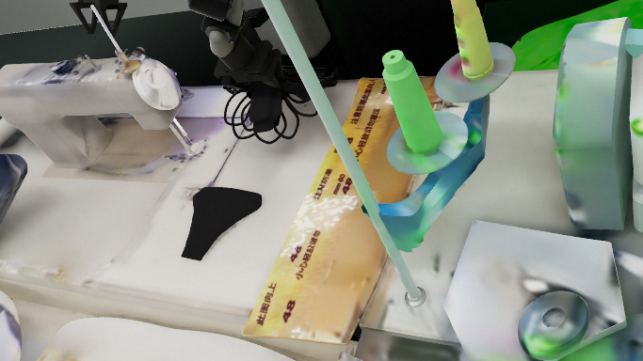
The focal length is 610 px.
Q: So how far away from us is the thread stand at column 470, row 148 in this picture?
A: 30.7 in
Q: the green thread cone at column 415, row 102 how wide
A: 1.6 in
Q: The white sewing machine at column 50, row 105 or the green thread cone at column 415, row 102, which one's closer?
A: The green thread cone
